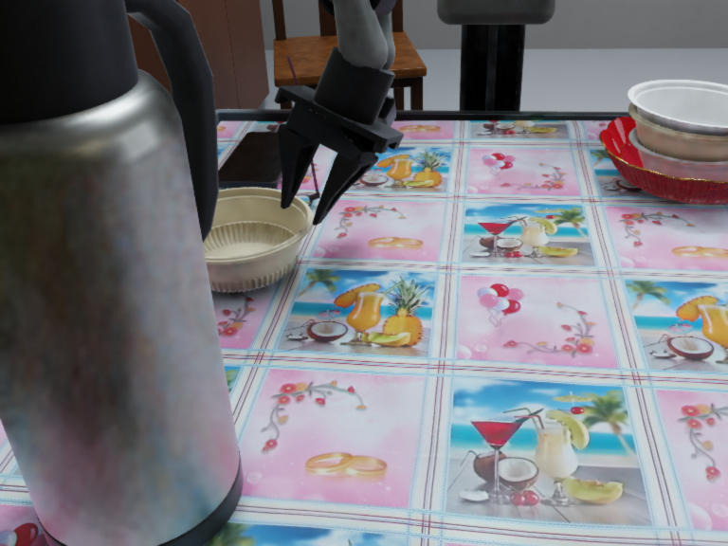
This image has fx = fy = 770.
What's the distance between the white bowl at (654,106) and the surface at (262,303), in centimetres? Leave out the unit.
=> 51.0
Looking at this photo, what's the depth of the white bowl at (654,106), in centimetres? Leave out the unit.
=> 87.8
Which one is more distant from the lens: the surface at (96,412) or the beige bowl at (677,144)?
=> beige bowl at (677,144)
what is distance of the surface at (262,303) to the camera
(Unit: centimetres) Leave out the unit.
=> 69.3
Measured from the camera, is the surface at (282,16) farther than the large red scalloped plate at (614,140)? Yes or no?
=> Yes.
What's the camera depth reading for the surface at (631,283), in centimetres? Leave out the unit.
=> 69.4
